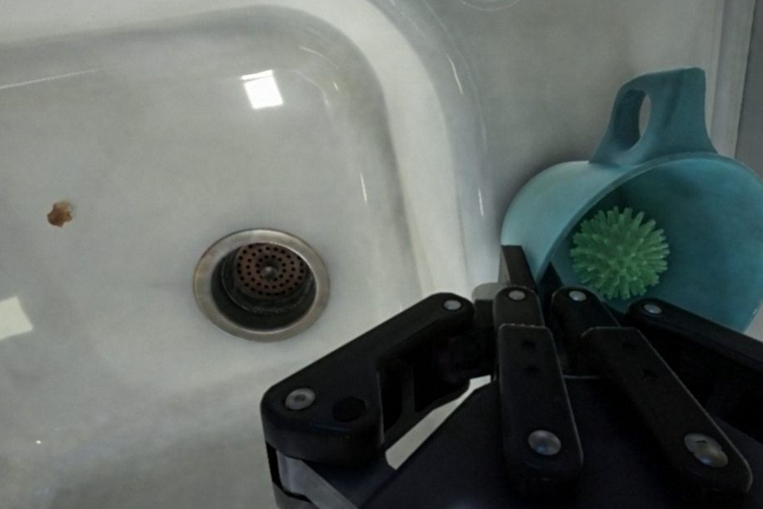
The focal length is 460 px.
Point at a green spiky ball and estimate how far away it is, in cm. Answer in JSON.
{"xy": [635, 250], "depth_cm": 18.9}
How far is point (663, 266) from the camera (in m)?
0.194
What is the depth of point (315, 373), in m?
0.094
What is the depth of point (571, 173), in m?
0.170
